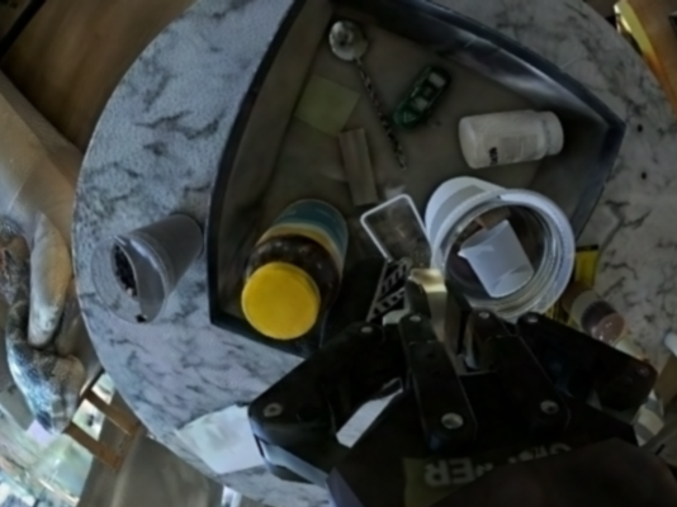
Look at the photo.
how about the yellow lidded jar at (308, 221), up or down from the gripper's centerline in the gripper cam?
=> up
Is the cup at (127, 307) still farther away than 5.5 centimetres along the line the tool tip is pointing? Reply YES or NO.
=> YES
Distance and direction, both horizontal and vertical, from the gripper's aim to the cup at (127, 307) in centimeters? Round it. Write numbers in words.
=> twenty-eight centimetres left, six centimetres down
How far should the hand move laterally to line up with the yellow lidded jar at (308, 221) in centimeters? Round it. Write numbers in words.
=> eight centimetres left
Would moving the gripper 20 centimetres in its pointing direction leave it still before the yellow lidded jar at (308, 221)? Reply YES or NO.
=> NO
